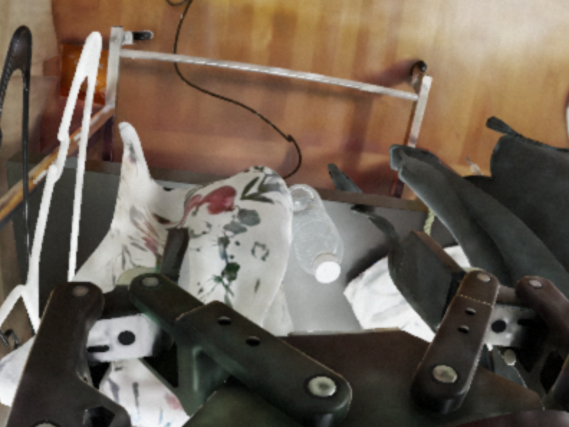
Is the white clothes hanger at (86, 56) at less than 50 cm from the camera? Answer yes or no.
Yes

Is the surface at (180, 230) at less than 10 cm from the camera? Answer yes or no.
No

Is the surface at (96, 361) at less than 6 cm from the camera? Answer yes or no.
No

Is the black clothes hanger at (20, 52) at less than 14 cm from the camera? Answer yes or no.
No

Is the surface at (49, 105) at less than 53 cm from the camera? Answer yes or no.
No

